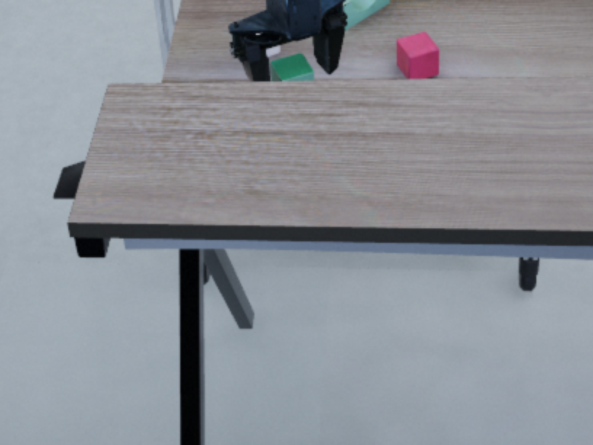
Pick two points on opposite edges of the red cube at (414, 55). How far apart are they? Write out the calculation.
True size: about 3.8 cm
Edges: (396, 55), (438, 55)
Size in the image = 438 - 396 = 42 px
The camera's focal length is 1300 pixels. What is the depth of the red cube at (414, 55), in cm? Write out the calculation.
Depth = focal length * true size / size in the image = 1300 * 3.8 / 42 = 117.6 cm
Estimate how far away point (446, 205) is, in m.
0.83
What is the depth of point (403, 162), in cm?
87.0
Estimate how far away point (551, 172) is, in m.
0.85
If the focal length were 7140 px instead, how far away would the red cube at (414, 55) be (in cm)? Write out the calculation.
Depth = focal length * true size / size in the image = 7140 * 3.8 / 42 = 646.0 cm
